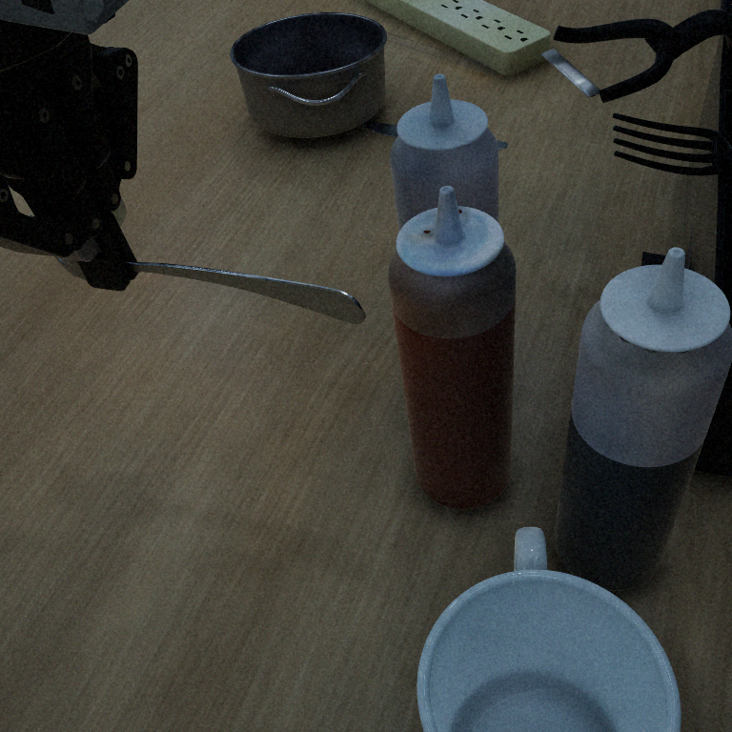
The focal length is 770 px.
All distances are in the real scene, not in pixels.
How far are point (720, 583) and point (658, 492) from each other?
0.090 metres

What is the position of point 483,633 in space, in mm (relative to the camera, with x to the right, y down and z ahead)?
(42, 95, 275)

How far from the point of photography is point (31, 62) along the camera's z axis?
0.305 meters

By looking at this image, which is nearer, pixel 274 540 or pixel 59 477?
pixel 274 540

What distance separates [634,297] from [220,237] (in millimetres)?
361

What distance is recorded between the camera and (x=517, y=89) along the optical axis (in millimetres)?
629

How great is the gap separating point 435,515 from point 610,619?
0.446ft

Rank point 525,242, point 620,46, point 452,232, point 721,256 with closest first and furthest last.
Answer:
1. point 452,232
2. point 721,256
3. point 525,242
4. point 620,46

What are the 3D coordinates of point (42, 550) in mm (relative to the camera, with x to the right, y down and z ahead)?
(-165, 94, 393)

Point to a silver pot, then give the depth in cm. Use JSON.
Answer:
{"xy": [293, 60], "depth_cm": 66.3}

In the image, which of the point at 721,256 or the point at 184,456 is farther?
the point at 184,456

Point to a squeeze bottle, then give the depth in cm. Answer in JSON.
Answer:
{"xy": [652, 441], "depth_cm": 25.8}

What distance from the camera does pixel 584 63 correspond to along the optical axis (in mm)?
642

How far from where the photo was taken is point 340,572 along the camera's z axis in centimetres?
36.4

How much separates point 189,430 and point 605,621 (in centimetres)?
25.7

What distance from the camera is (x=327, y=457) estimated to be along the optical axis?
40.9cm

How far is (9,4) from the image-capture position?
0.713 ft

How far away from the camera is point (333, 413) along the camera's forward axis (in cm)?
42.8

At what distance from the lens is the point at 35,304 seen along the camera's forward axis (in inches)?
20.62
